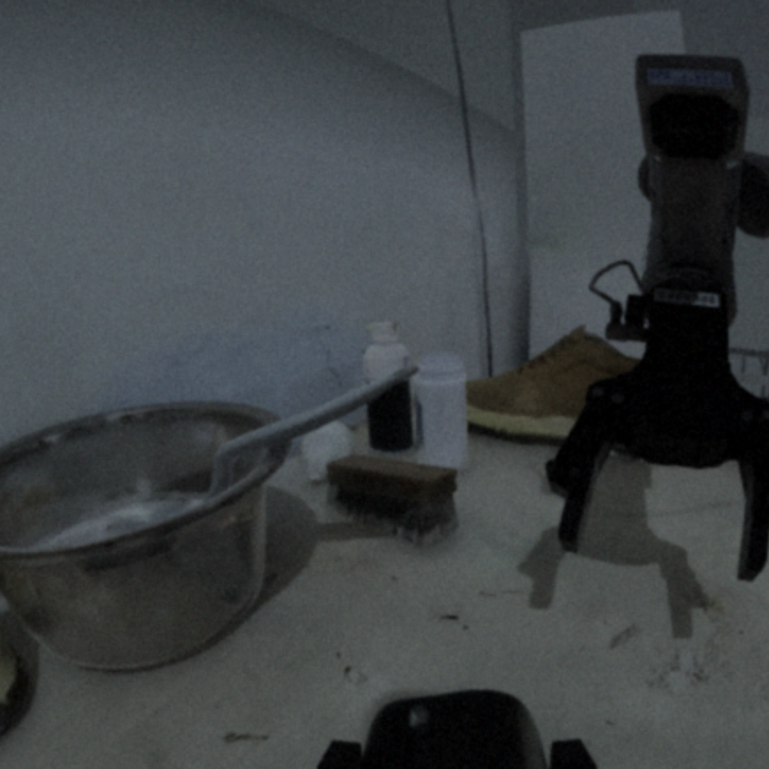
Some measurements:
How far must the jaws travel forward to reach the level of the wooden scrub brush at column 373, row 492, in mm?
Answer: Close to 212 mm.
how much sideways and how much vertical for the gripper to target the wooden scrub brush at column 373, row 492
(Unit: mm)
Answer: Roughly 57 mm to the left and 82 mm up.
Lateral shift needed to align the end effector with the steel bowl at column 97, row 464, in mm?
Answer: Roughly 256 mm to the left.
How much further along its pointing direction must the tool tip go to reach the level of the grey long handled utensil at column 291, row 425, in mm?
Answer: About 101 mm along the axis.
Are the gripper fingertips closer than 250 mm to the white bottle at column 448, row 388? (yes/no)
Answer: no
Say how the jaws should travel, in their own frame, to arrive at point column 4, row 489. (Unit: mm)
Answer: 282 mm to the left, 72 mm up and 88 mm forward.
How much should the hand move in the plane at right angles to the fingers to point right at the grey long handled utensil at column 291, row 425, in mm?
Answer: It needs 80 mm to the left and 114 mm up.
